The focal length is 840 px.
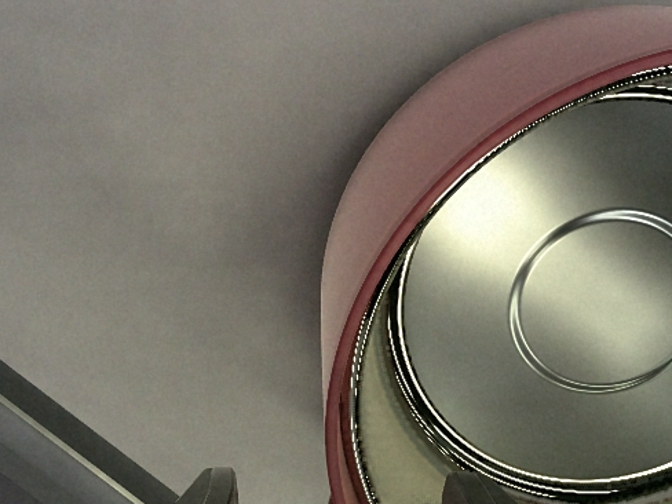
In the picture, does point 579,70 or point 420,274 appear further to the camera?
point 420,274

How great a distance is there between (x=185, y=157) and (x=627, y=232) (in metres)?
0.110

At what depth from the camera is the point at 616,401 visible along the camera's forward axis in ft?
0.736

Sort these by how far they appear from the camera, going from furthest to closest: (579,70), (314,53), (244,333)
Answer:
(244,333) → (314,53) → (579,70)

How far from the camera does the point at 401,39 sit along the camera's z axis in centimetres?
19.8

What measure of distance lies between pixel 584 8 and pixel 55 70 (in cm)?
12.5

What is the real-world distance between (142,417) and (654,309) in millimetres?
138

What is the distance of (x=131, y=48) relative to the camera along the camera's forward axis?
198mm

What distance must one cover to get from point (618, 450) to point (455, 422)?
1.81 inches

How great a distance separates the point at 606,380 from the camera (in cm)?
22.2

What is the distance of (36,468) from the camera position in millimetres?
272

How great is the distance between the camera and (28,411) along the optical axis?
0.265 m

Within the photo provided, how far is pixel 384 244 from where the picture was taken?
0.145 m

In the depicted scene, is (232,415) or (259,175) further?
(232,415)

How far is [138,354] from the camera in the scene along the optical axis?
0.737ft

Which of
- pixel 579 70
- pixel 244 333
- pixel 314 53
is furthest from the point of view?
pixel 244 333

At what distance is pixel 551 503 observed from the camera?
0.760 ft

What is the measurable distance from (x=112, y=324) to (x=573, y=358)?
121 mm

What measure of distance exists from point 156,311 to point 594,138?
11.8 cm

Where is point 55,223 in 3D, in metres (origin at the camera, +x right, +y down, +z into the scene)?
(-0.070, -0.007, 0.212)

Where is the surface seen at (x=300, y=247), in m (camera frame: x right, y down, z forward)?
(-0.009, -0.001, 0.215)

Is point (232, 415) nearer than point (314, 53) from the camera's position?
No

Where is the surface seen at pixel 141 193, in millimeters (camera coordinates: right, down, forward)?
(-48, -15, 210)
